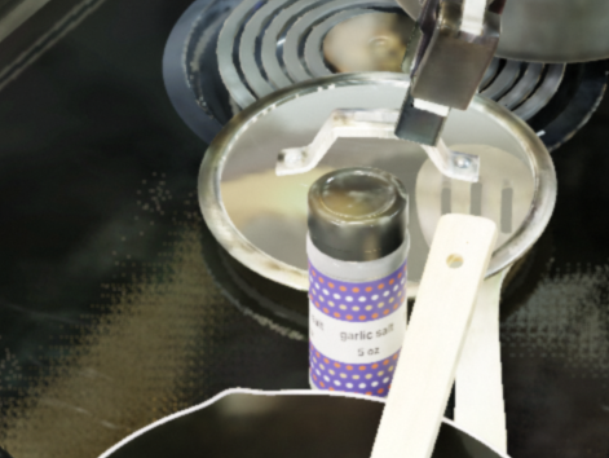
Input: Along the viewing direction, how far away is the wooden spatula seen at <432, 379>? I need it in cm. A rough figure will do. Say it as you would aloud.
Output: One hundred twenty-one centimetres.
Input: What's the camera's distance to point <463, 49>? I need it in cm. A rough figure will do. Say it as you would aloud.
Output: One hundred thirty-three centimetres.
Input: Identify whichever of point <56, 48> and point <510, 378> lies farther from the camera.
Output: Point <56, 48>.
